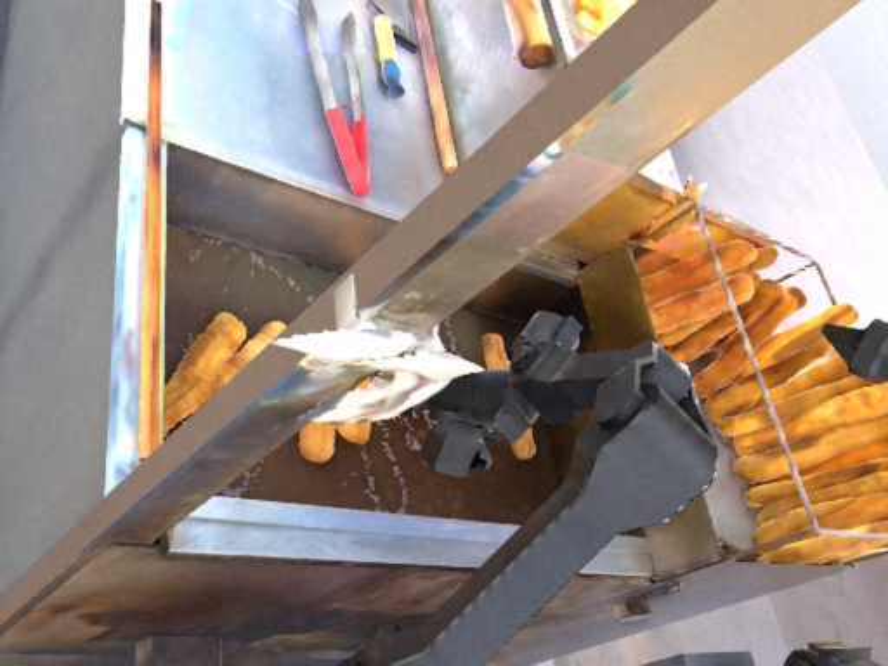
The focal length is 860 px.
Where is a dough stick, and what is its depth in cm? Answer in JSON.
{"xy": [202, 363], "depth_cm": 96.3}
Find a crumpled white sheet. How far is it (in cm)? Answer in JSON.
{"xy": [424, 354], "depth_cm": 44.9}
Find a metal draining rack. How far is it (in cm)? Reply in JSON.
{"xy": [679, 547], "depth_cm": 106.5}
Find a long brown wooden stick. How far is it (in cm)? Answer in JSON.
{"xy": [150, 434], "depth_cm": 72.8}
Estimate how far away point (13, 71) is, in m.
1.646
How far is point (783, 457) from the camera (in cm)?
123.8
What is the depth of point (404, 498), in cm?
106.9
